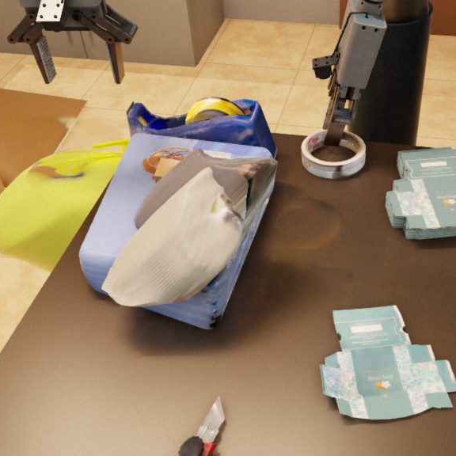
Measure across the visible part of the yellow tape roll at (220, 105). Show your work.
Actual size ≈ 7.1 cm
Edge pixels: (188, 111), (236, 104)
Apparent size = sqrt((236 - 188)^2 + (111 - 104)^2) = 49 px
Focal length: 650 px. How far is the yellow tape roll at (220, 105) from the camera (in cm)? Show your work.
Distance = focal length * actual size / apparent size = 650 * 7.1 / 49 = 94.2 cm
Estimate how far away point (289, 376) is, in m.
0.71
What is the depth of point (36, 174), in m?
1.24
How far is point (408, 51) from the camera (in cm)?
122.6
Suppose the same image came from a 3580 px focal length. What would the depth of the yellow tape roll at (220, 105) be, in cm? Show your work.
Distance = focal length * actual size / apparent size = 3580 * 7.1 / 49 = 518.7 cm
